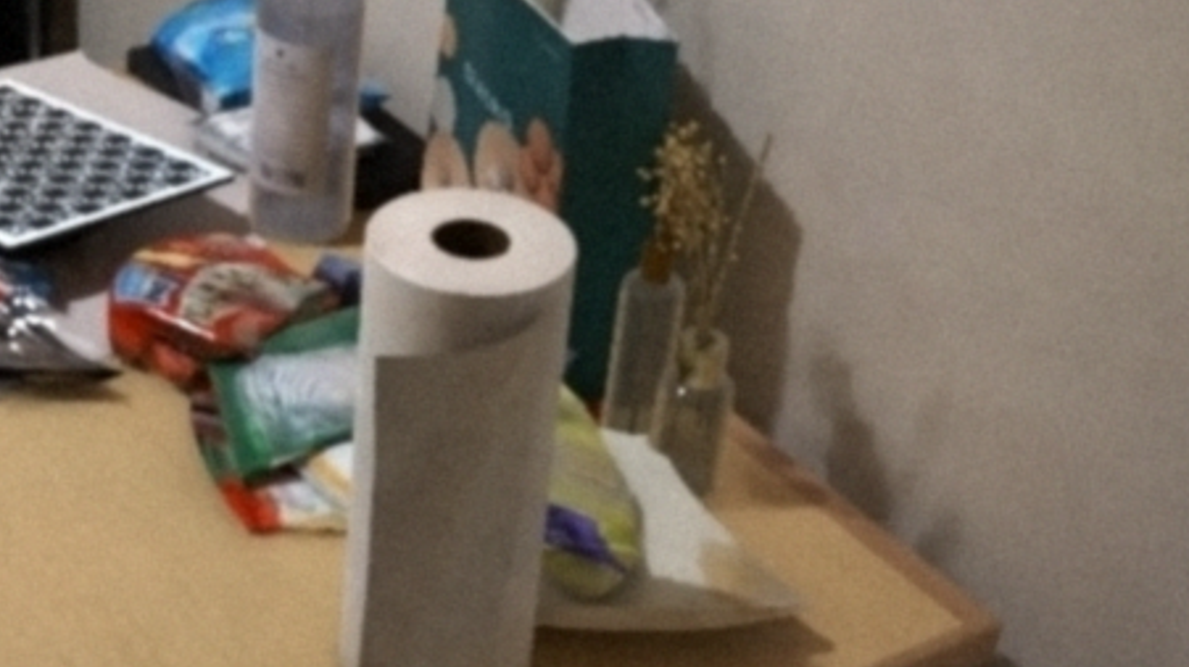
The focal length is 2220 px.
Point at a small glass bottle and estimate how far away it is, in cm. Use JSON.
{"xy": [697, 417], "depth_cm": 137.6}
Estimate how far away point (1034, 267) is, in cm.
129.0
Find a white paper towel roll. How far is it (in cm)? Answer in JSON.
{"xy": [496, 312], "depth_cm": 109.0}
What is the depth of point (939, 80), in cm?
132.1
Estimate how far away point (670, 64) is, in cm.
138.7
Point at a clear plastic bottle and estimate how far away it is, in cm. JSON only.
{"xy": [291, 3], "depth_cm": 156.2}
